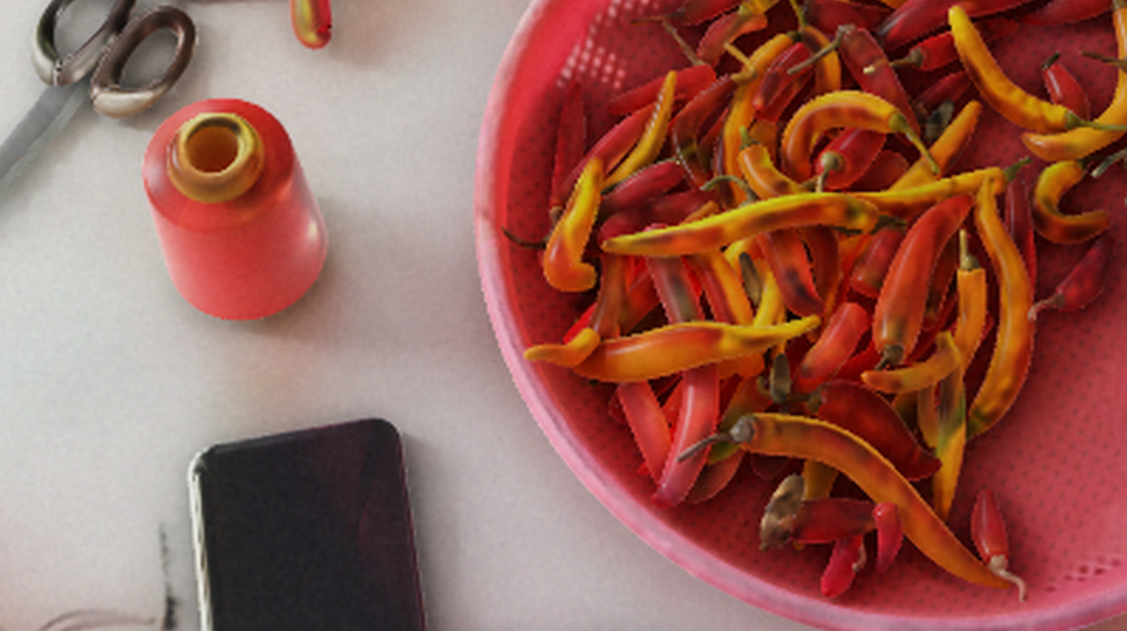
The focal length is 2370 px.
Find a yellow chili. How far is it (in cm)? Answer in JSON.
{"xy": [799, 140], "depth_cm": 98.3}
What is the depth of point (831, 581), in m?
0.89
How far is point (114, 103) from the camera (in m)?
0.99
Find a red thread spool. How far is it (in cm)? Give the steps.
Pixel: (230, 205)
Opposite edges: (159, 233), (308, 183)
Apparent span = √((308 − 159)² + (233 − 183)²) = 157 px
Physical span ≈ 5.8 cm
Depth = focal length × physical span ÷ apparent span = 2370 × 5.8 ÷ 157 = 87.6 cm
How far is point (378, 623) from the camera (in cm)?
89.0
